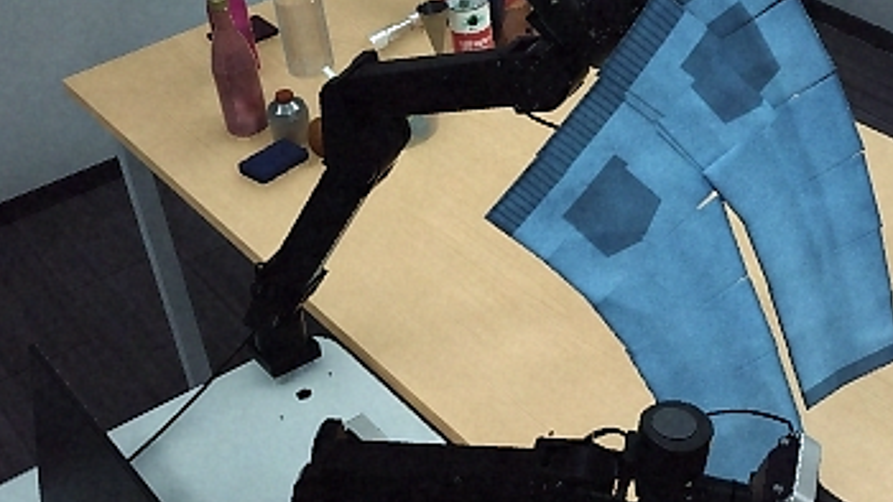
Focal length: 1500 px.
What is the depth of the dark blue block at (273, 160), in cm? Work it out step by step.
Physical size ≈ 9.1 cm
Edges: (247, 176), (300, 145)
Apparent size = √((300 - 247)² + (176 - 145)²) = 61 px
Distance from the camera = focal length × physical size / apparent size = 1500 × 9.1 / 61 = 223.8 cm
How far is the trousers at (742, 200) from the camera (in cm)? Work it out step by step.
Physical size ≈ 28.5 cm
Edges: (608, 326), (846, 104)
Apparent size = √((846 - 608)² + (326 - 104)²) = 325 px
Distance from the camera = focal length × physical size / apparent size = 1500 × 28.5 / 325 = 131.5 cm
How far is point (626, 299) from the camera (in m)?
1.344
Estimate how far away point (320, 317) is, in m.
1.922
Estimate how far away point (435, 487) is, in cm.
130.5
